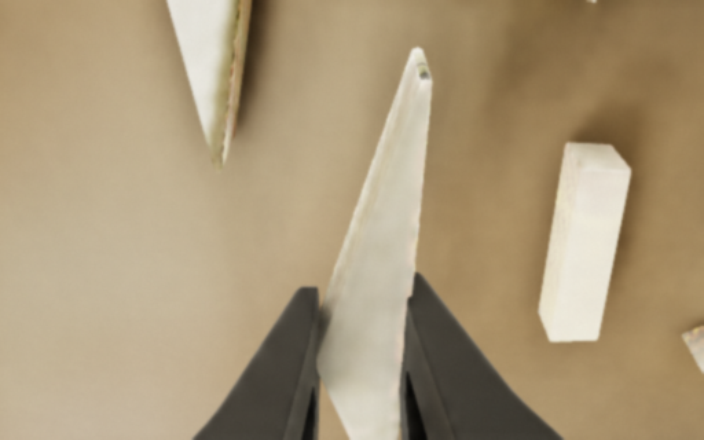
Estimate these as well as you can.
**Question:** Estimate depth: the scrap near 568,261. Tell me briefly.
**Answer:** That's 0.105 m.

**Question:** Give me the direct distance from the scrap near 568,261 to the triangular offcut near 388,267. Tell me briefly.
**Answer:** I'd say 0.052 m.

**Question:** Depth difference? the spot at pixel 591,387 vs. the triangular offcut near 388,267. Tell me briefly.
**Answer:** 0.077 m.

